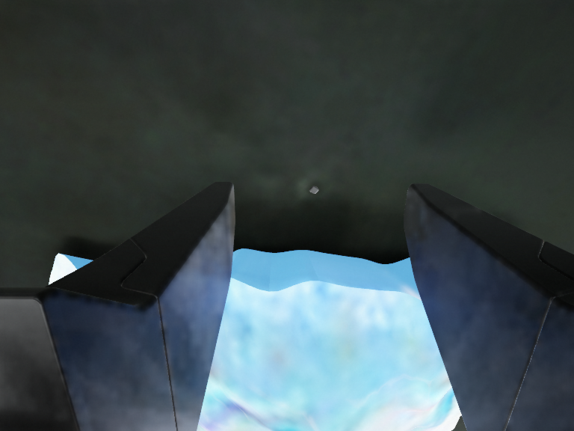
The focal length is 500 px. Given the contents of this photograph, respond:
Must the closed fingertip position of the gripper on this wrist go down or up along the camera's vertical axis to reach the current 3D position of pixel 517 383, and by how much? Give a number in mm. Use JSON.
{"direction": "down", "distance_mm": 25}

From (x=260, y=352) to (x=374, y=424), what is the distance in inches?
1.65

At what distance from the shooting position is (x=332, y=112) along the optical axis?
119mm

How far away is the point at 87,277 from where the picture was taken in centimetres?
6.4

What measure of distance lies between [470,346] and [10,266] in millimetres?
133

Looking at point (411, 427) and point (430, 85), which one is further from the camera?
point (411, 427)

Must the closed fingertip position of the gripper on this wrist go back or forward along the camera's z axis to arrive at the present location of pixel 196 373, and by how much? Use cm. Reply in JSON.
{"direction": "back", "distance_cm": 3.1}

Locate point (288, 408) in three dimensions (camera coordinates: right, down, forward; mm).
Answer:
(0, 48, 126)

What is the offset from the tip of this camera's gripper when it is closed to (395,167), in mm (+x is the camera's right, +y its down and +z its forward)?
(21, -10, 18)

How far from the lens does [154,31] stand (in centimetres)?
10.5

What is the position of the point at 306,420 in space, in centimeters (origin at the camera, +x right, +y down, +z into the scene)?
(0.5, 5.2, 12.8)

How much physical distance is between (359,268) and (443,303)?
0.052 metres

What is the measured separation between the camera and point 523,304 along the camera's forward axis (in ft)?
0.218

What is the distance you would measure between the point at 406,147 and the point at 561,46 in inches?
1.53

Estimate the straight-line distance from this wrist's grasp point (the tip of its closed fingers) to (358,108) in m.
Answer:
0.026

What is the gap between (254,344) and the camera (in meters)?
0.123

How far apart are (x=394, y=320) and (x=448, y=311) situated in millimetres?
40

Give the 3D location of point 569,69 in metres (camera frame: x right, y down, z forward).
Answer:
(0.063, -0.033, 0.112)

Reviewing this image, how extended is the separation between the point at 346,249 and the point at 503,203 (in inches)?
1.78

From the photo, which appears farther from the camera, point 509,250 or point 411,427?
point 411,427

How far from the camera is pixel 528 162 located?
5.10 inches

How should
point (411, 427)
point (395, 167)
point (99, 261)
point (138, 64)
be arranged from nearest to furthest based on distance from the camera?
1. point (99, 261)
2. point (138, 64)
3. point (395, 167)
4. point (411, 427)

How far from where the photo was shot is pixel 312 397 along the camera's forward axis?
126 millimetres

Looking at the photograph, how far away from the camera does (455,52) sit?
0.109 metres

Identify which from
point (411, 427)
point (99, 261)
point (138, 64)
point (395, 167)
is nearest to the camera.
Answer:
point (99, 261)

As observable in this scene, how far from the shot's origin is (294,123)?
0.120 m
